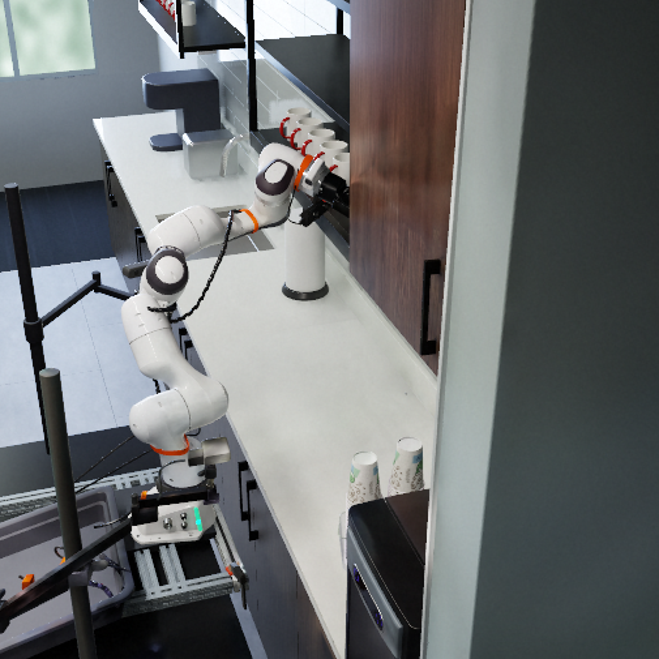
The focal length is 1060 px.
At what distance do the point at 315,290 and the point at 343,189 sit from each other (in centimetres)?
116.3

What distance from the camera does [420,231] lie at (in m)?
2.238

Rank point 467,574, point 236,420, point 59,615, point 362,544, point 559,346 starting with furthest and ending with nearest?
point 236,420, point 59,615, point 362,544, point 467,574, point 559,346

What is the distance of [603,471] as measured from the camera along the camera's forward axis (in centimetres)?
139.9

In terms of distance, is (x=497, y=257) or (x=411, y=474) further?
(x=411, y=474)

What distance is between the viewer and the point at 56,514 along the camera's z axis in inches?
104.18

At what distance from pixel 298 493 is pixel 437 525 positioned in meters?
1.404

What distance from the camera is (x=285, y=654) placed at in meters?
3.093

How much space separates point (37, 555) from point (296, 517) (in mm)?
672

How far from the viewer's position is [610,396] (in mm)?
1340

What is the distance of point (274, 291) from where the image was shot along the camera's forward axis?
400.4cm

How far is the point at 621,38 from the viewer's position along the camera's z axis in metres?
1.112

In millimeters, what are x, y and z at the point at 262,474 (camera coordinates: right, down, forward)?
(-188, 409, 2982)

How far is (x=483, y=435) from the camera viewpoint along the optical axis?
132.8cm

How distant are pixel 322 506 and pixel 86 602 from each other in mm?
882

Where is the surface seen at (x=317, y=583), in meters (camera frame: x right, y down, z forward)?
(-0.029, 0.624, 2.584)

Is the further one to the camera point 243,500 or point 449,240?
point 243,500

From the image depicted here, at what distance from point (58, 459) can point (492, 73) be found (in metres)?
1.146

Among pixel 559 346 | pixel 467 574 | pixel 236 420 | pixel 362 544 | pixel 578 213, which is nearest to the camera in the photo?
pixel 578 213

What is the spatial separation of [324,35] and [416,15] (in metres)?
1.499

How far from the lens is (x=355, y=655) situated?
230.7cm

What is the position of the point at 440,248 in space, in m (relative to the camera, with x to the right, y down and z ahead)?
(0.225, -0.164, 2.152)

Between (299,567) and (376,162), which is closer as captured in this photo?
(376,162)
